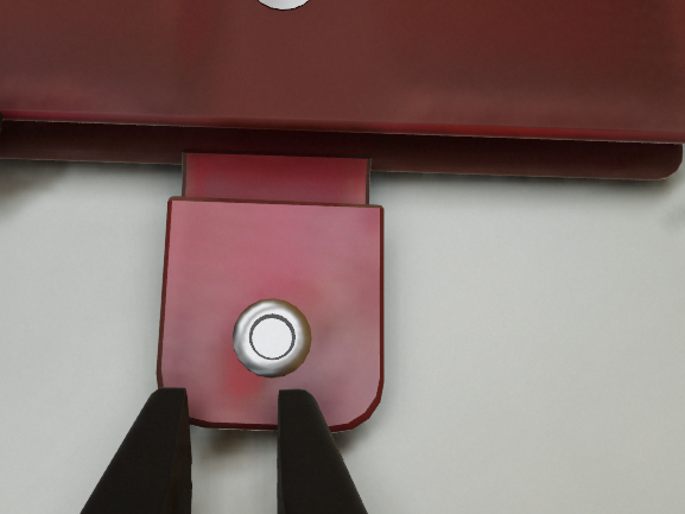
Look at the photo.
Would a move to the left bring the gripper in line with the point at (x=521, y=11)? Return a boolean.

false

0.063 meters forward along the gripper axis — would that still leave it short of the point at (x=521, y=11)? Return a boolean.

false

